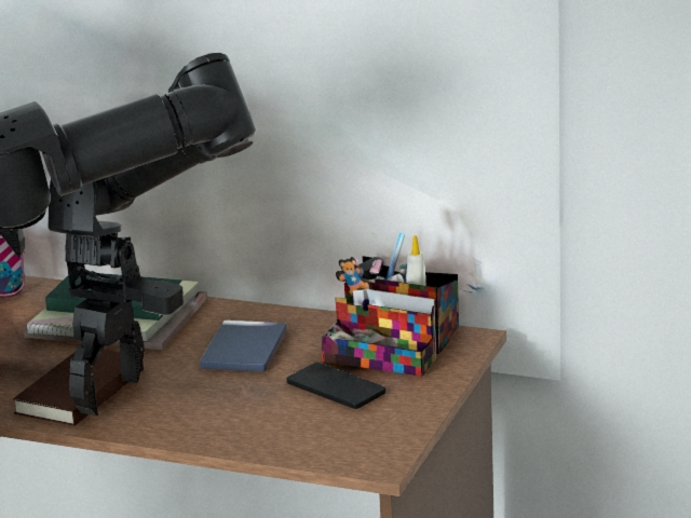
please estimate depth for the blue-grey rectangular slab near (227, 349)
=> roughly 3.15 meters
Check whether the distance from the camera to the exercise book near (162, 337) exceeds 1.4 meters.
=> yes
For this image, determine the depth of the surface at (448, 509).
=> roughly 3.07 meters
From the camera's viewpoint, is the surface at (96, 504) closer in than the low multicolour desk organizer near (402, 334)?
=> no
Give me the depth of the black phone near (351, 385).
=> roughly 3.02 meters
